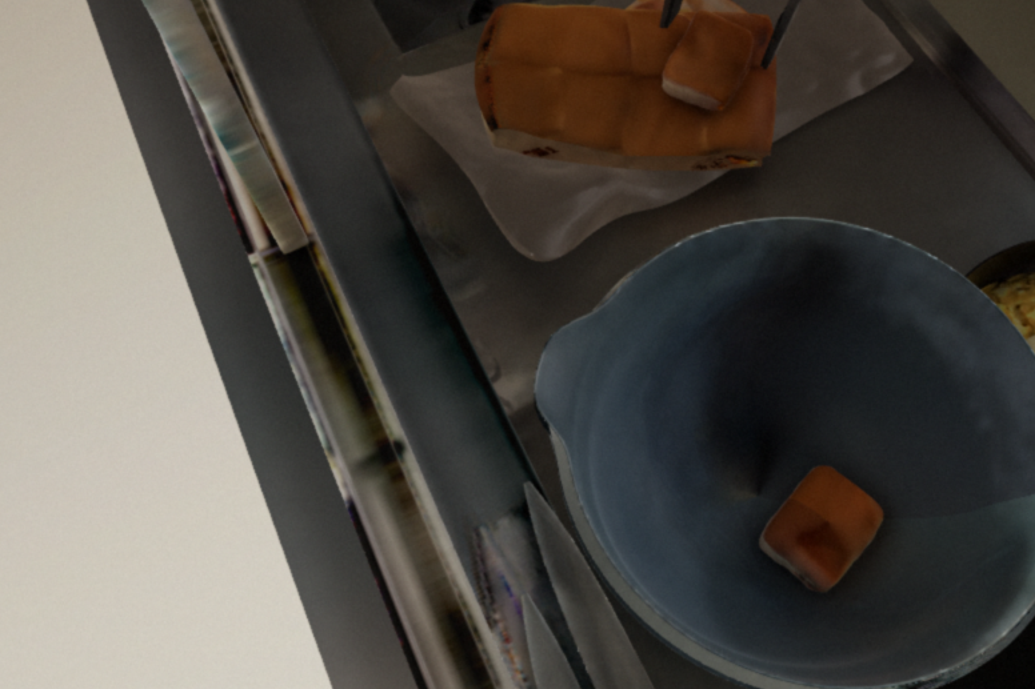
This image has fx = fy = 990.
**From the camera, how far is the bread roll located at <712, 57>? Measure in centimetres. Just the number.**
87.2

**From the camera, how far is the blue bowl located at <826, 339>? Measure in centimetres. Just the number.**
80.5

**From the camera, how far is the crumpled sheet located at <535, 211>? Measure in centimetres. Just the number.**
90.0

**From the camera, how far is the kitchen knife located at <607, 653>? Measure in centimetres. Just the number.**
55.4

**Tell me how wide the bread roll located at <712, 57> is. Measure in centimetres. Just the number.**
6.8

